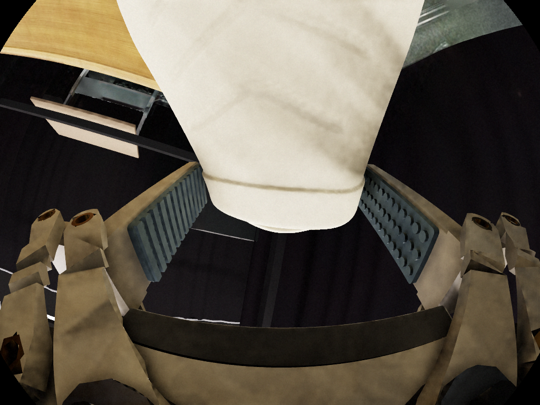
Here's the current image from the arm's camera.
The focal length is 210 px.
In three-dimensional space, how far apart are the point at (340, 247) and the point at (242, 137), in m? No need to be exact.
about 1.21 m

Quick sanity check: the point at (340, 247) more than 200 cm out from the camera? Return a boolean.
false

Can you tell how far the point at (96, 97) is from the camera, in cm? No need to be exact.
about 109 cm

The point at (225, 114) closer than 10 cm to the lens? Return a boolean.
true

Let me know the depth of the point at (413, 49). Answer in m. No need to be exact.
about 0.82 m

